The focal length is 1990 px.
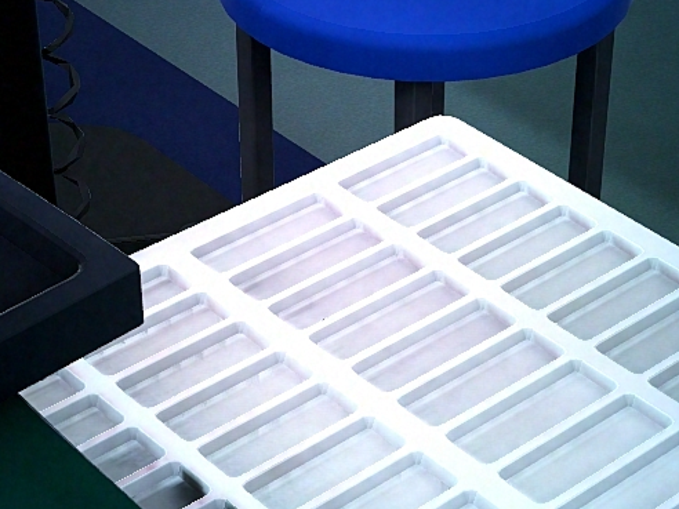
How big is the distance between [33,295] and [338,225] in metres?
0.29

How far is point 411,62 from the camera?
1.39 m

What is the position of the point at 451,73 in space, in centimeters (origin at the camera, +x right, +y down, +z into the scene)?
(7.9, -12.7, 139.2)

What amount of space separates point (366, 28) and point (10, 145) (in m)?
0.26

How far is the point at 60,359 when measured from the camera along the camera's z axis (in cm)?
61.4

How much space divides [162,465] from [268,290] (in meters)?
0.13

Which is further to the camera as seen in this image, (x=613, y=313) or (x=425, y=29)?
(x=425, y=29)

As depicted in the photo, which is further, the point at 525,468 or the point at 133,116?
the point at 133,116

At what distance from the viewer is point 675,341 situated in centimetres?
84.4

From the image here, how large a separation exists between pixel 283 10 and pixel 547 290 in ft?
1.94

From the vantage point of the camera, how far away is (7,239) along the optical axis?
657 mm

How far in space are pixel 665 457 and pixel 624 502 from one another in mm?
33

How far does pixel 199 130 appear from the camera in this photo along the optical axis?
2.16 m

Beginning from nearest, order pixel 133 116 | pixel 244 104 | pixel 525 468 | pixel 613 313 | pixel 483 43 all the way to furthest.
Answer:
pixel 525 468 → pixel 613 313 → pixel 483 43 → pixel 244 104 → pixel 133 116

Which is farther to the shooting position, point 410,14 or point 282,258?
point 410,14

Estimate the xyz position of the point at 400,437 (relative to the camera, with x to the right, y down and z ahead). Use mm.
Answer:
(24, 73, 787)

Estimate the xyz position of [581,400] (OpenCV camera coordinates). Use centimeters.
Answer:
(9.9, 6.0, 81.2)

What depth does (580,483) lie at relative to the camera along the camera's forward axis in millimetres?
763

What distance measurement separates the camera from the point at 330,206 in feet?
3.04

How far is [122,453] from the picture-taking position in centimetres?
78.6

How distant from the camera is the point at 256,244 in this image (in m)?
0.90

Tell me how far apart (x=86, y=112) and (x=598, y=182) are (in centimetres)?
76.7

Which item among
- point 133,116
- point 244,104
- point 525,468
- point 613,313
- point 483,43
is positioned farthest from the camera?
point 133,116
